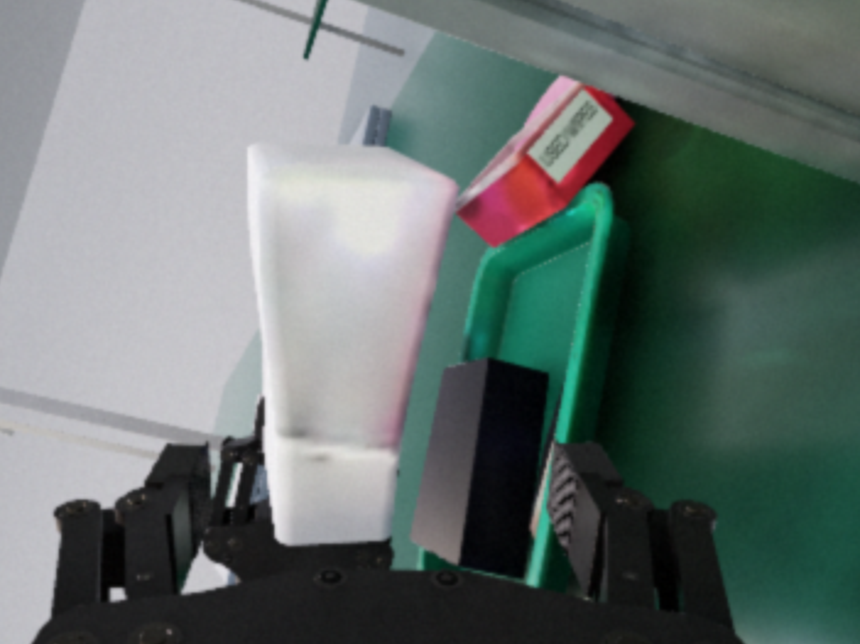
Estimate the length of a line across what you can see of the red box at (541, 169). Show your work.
True size ≈ 13.2 cm
Edge pixels: (478, 233), (612, 99)
Size in pixels = √((612 - 478)² + (233 - 99)²) = 190 px
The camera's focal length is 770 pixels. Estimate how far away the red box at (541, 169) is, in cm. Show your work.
Depth = focal length · true size / size in pixels = 770 · 13.2 / 190 = 53.5 cm
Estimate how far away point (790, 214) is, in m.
0.342
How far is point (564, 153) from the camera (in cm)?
48.2
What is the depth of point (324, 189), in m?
0.262
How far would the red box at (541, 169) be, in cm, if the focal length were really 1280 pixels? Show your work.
Depth = focal length · true size / size in pixels = 1280 · 13.2 / 190 = 88.9 cm
